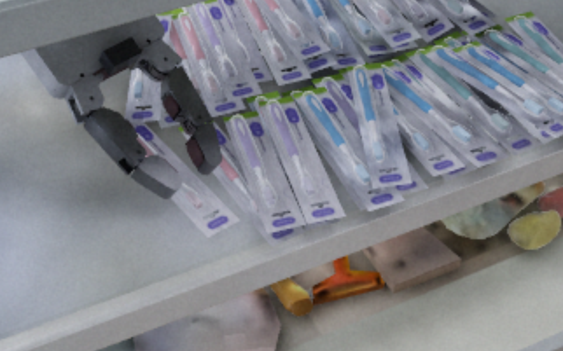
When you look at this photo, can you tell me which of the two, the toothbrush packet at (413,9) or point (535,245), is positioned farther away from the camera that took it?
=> point (535,245)
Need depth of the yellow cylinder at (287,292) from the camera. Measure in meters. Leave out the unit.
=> 1.79
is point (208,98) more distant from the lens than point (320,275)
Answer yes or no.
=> No
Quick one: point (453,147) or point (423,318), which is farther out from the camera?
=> point (423,318)
